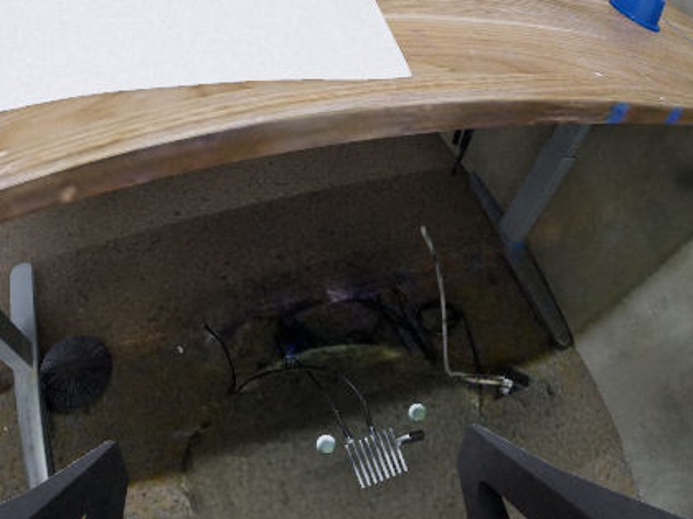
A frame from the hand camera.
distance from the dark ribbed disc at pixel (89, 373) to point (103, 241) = 437 millimetres
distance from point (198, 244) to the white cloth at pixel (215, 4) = 985 millimetres
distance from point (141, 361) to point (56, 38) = 890 millimetres
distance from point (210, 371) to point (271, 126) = 901 millimetres
